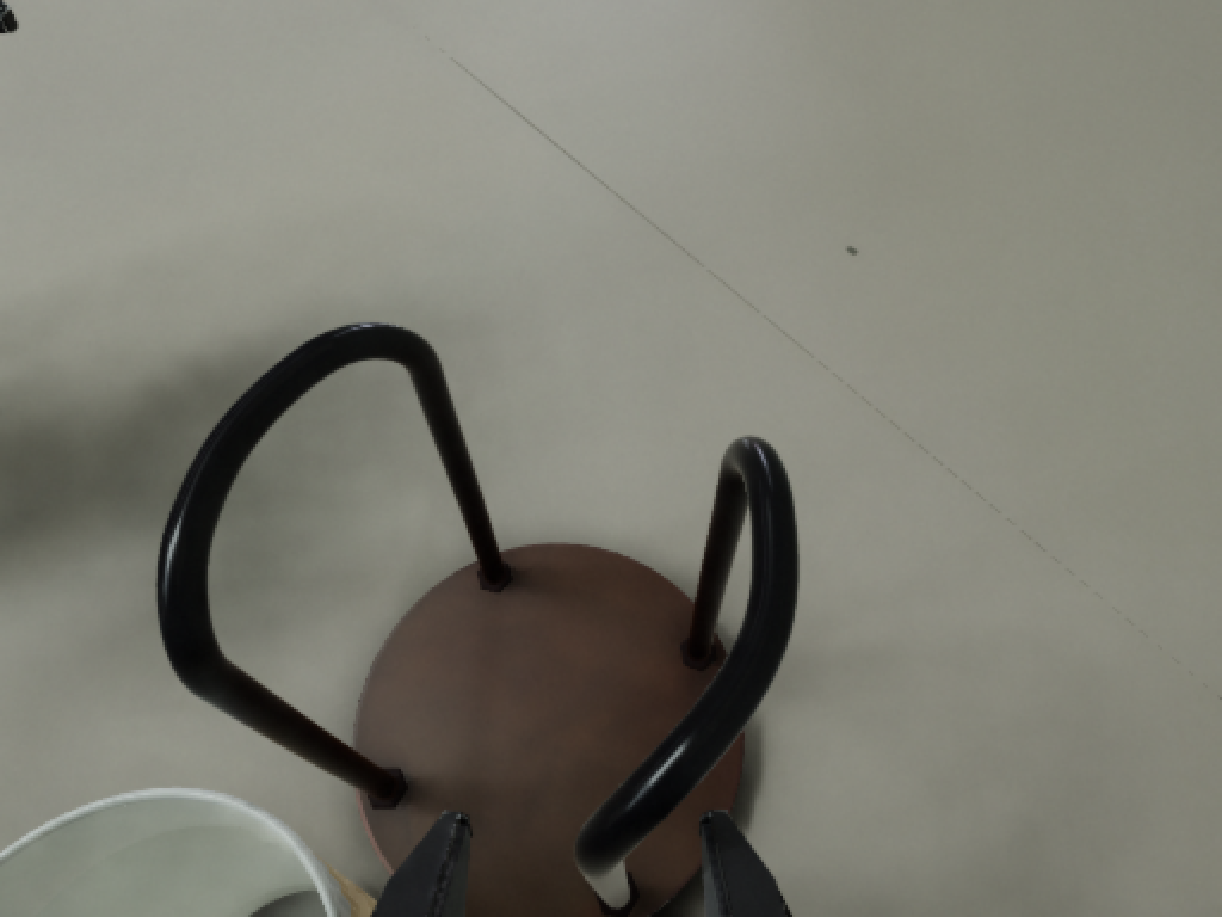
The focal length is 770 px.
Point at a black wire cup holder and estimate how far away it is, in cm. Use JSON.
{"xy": [566, 782], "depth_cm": 19.7}
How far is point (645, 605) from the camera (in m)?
0.22
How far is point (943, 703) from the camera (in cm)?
21.6
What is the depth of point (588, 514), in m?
0.25
